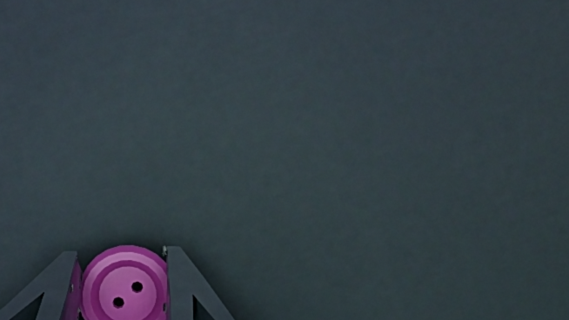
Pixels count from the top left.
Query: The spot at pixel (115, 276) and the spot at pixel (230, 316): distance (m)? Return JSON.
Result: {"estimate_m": 0.022}
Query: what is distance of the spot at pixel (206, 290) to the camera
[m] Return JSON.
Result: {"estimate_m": 0.088}
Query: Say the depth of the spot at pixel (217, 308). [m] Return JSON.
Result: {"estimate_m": 0.085}
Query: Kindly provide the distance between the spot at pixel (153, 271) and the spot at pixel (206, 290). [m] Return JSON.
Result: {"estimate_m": 0.014}
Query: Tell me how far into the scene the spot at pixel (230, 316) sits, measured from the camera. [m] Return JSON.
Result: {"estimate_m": 0.084}
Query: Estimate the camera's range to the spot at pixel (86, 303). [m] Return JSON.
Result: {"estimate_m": 0.099}
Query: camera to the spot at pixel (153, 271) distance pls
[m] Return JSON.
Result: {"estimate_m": 0.100}
